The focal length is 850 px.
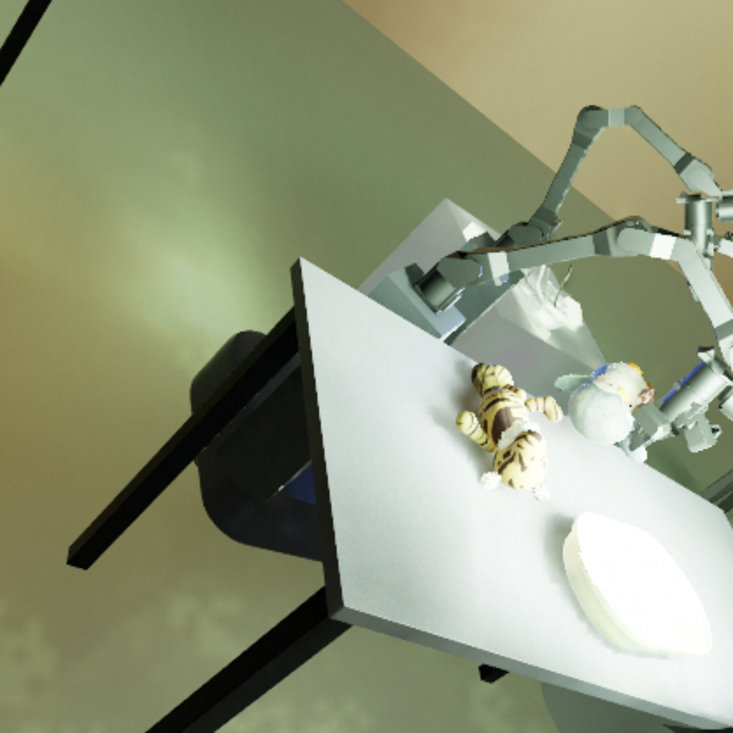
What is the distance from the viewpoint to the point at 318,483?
977mm

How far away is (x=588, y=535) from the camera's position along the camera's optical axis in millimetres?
1278

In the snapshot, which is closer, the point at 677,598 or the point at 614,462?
the point at 677,598

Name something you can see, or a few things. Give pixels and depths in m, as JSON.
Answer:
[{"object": "tiger plush", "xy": [498, 400], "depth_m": 1.257}, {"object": "penguin plush", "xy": [597, 398], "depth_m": 1.372}, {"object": "basket", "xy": [618, 577], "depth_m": 1.286}]

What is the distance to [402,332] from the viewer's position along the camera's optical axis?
1.345 metres

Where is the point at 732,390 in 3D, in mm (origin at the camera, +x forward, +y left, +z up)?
(1335, -591, -37)

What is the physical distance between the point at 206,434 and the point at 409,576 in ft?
1.852

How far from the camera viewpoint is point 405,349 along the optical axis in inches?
51.71

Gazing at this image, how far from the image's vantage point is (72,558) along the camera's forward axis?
157.9 centimetres

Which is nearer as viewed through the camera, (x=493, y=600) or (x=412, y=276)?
(x=493, y=600)

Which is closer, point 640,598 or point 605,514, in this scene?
point 640,598

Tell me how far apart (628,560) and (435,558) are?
501 millimetres

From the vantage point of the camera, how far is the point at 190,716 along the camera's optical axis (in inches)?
40.95

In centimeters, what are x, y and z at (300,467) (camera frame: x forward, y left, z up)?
(162.9, 12.4, -19.1)

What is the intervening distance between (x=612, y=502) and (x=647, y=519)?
4.41 inches

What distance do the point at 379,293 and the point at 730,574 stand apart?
911 millimetres

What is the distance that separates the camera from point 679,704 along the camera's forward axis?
3.824 feet

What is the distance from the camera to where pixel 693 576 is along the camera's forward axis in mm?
1510
